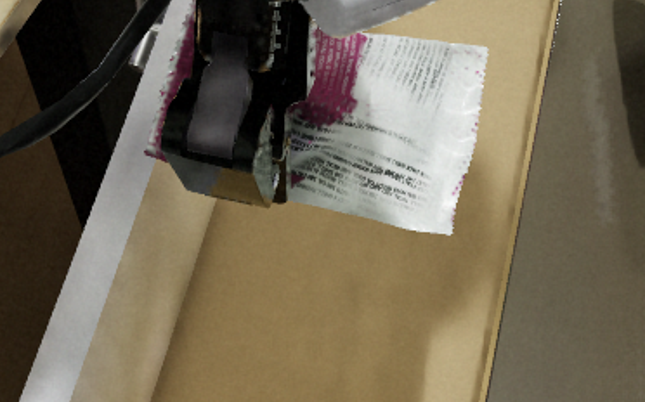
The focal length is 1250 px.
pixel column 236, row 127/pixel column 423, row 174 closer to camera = pixel column 236, row 127
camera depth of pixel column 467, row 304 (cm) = 66.3
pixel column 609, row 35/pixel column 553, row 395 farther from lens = pixel column 609, row 35
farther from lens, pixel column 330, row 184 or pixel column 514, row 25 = pixel column 514, row 25
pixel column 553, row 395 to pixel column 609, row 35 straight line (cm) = 16.0
